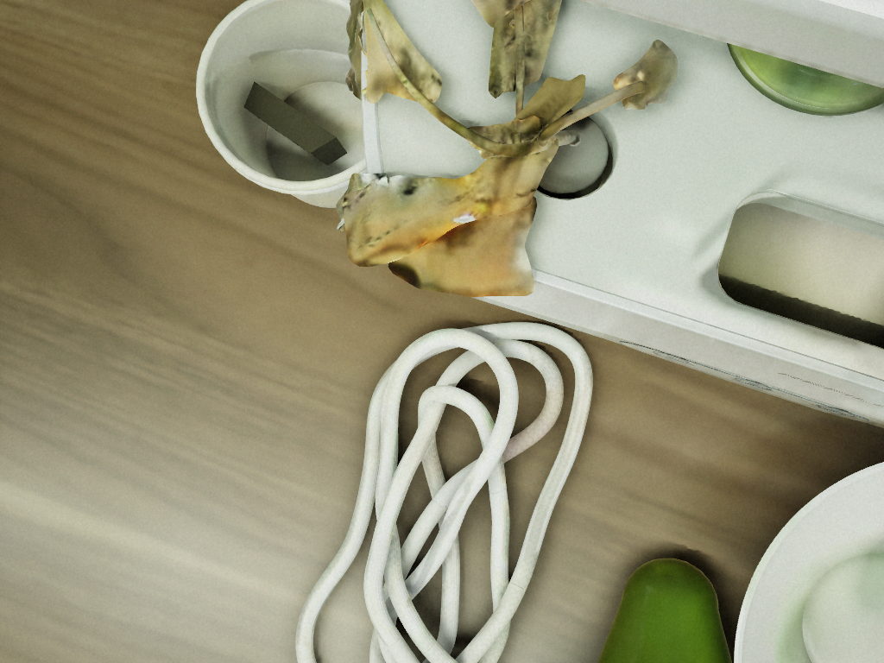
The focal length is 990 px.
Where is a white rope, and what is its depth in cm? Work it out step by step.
Position in the image: (382, 448)
Edges: (361, 473), (544, 534)
Span in the image = sqrt((544 - 361)^2 + (534 - 473)^2) = 193 px
True span: about 6.6 cm
Depth = focal length * true span / span in the image = 990 * 6.6 / 193 = 33.9 cm
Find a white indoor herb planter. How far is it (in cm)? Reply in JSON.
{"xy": [709, 344], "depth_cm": 22.1}
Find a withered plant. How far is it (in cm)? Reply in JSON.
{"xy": [428, 217], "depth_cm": 20.0}
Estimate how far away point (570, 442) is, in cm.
34.1
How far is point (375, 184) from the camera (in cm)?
20.3
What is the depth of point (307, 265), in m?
0.355
